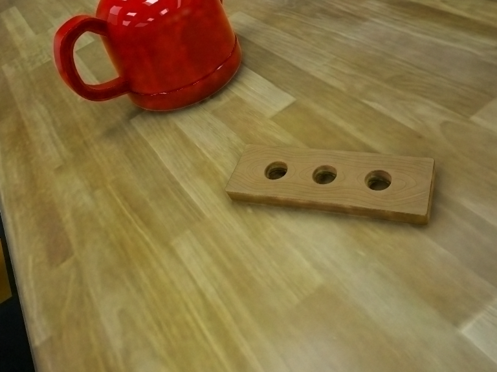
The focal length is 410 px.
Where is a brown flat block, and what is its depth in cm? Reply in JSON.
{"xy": [244, 185], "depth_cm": 25.2}
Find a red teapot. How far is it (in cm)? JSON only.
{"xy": [180, 62], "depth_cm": 31.5}
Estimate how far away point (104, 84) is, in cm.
33.5
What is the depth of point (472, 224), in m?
0.208
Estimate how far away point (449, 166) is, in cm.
23.5
